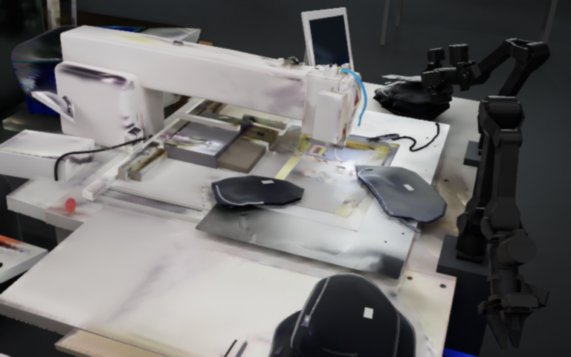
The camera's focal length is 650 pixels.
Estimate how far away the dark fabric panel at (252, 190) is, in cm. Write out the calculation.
Actual size ≈ 25.6 cm
Edges: (212, 192), (304, 188)
Apparent size = sqrt((304 - 212)^2 + (192 - 188)^2) = 92 px
Depth = focal length * actual size / apparent size = 650 * 25.6 / 92 = 180.9 cm
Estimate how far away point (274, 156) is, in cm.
197.2
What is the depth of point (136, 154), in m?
1.871
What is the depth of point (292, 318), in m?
1.322
